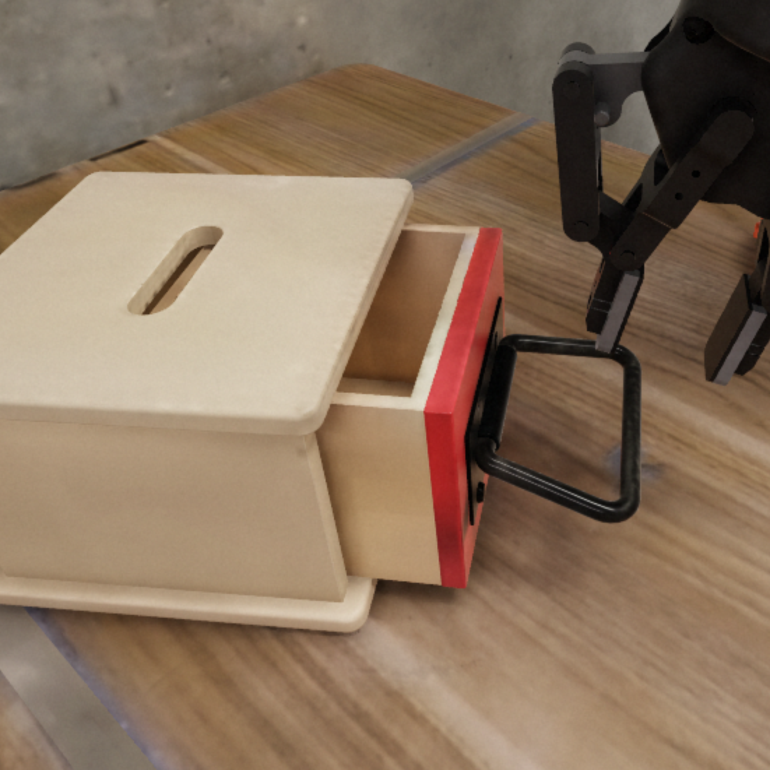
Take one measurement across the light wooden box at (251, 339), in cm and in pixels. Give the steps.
Physical span ≈ 18.1 cm
Opposite edges: (245, 624), (255, 174)
Apparent span = √((255 - 245)² + (624 - 174)²) = 450 px
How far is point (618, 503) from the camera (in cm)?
29.9
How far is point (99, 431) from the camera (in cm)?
27.3
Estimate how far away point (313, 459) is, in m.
0.274
